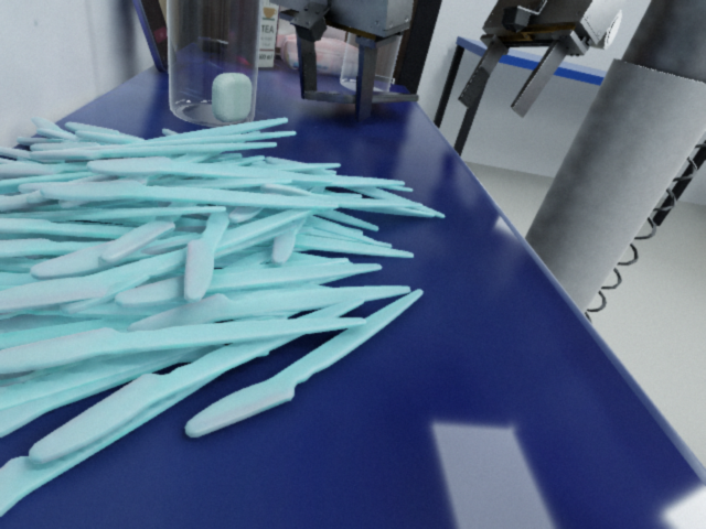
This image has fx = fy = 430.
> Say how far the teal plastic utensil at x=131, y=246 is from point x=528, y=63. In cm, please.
236.6
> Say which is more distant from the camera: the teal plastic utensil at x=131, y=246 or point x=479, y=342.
point x=479, y=342
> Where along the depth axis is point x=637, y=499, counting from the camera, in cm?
17.1
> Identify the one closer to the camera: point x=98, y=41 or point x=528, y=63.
point x=98, y=41
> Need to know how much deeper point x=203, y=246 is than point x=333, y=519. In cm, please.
6.5
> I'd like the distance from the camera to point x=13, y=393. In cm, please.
14.7
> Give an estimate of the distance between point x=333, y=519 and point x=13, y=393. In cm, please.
11.7
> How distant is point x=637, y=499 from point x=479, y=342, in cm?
9.2
